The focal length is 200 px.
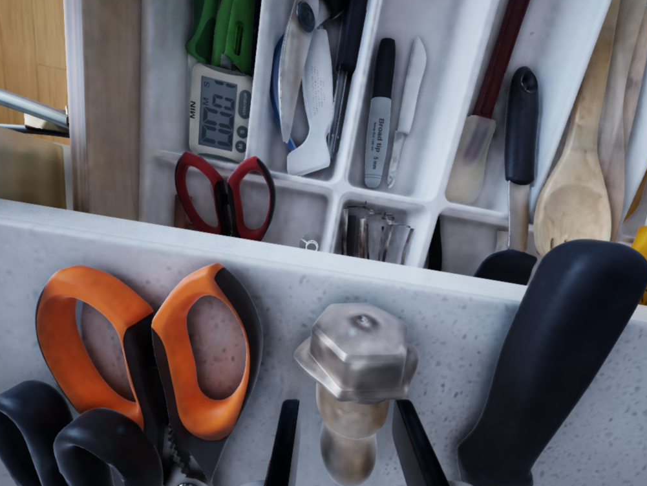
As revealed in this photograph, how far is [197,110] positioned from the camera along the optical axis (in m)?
0.20

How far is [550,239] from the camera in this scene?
185 millimetres

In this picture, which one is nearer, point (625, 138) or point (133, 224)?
point (133, 224)

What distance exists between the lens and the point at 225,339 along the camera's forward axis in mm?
99

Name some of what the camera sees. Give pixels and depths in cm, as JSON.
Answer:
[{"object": "broad tip marker", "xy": [381, 84], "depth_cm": 20.0}, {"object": "black handled knife", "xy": [541, 343], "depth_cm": 8.2}, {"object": "black handled utensil", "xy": [514, 266], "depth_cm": 20.3}, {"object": "orange handled scissors", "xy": [165, 389], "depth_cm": 8.7}]

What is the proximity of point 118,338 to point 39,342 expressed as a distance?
24 millimetres

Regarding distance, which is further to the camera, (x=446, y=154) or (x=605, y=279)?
(x=446, y=154)

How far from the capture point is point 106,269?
0.300 ft

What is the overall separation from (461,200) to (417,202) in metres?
0.08

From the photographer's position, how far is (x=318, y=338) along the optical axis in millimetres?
71

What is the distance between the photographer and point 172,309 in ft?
0.26

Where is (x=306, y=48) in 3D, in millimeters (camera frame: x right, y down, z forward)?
(-16, -171, 175)

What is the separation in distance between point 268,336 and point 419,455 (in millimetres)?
72

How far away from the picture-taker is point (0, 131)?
0.429ft

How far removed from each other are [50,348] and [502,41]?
1.323ft

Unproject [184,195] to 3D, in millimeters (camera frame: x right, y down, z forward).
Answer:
(-132, -46, 190)

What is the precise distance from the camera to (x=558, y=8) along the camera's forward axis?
0.20 metres

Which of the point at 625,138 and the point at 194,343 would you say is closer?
the point at 194,343
